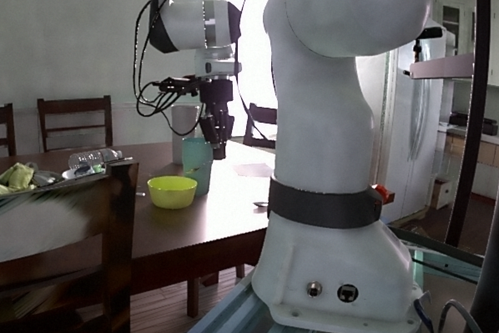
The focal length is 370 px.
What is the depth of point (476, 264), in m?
0.473
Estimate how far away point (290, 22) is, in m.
0.352
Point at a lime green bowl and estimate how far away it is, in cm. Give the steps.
Position in the image: (173, 194)
Endpoints: (150, 192), (195, 192)
Apparent size = 195 - 150 = 45 px
True size: about 10.6 cm
Depth = focal length * true size / apparent size = 370 * 10.6 / 45 = 87.2 cm
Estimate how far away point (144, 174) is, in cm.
113.6
